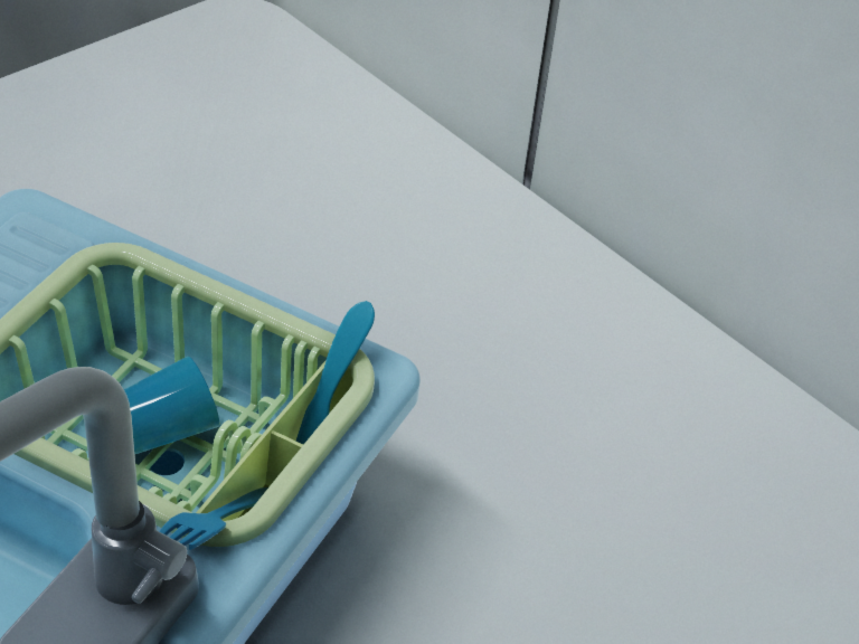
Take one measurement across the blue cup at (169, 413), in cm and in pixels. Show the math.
Actual span ≈ 3.7 cm
Edges: (156, 372), (178, 440)
Span in pixels = √((178 − 156)² + (440 − 372)²) = 71 px
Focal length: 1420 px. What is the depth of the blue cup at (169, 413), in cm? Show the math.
Distance = focal length × actual span ÷ span in pixels = 1420 × 3.7 ÷ 71 = 74.0 cm
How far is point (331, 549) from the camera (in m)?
0.773
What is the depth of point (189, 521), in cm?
63.8
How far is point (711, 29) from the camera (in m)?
0.829
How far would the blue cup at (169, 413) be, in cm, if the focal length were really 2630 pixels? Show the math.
Distance = focal length × actual span ÷ span in pixels = 2630 × 3.7 ÷ 71 = 137.1 cm
